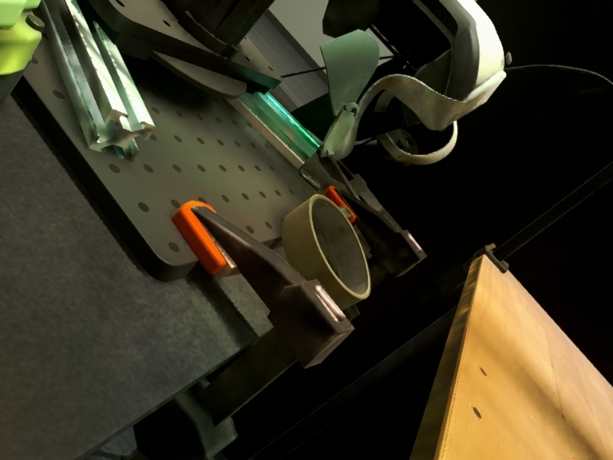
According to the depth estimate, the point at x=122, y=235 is twenty-four centimetres from the camera.
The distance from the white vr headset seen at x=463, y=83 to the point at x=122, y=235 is thirty-four centimetres.
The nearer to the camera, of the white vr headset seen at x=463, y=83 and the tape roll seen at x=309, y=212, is the tape roll.
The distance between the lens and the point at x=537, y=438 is forty-three centimetres.
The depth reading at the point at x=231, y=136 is forty centimetres.
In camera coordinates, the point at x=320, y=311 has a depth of twenty-four centimetres.
